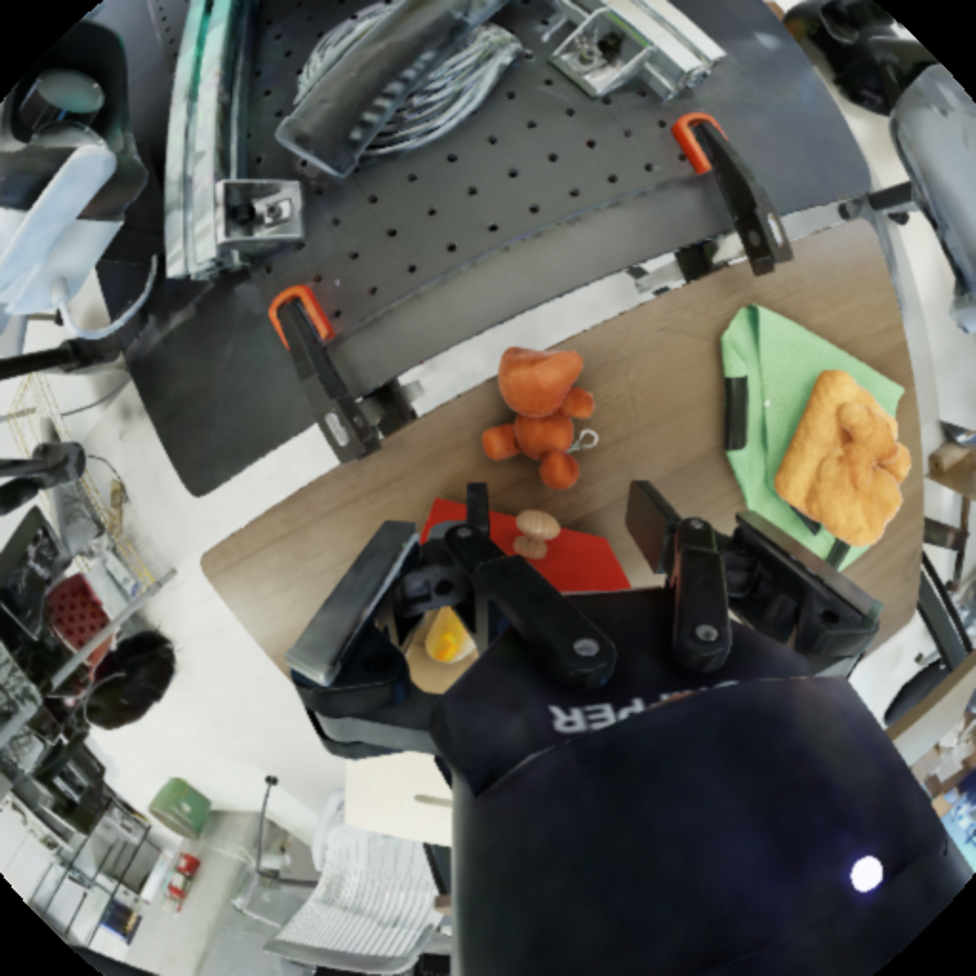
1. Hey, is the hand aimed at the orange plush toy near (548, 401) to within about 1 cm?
No
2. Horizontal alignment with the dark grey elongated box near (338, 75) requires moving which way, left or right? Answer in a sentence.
Aligning the TCP with the dark grey elongated box near (338, 75) requires a shift to the left.
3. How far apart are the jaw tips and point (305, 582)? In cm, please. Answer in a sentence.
Point (305, 582) is located 22.2 cm from the end effector's fingertips.
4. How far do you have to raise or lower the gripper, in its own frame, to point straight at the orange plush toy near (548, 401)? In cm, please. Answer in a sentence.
In the end effector's frame, the vertical correction needed to align with the orange plush toy near (548, 401) is 2.8 cm up.
